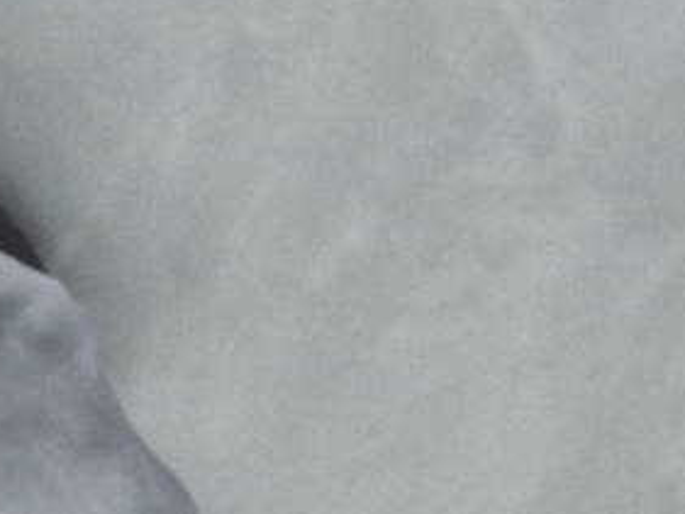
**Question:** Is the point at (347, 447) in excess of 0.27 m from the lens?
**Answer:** yes

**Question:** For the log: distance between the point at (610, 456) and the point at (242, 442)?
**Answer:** 0.081 m

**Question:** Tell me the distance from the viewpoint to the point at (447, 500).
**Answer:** 0.395 m

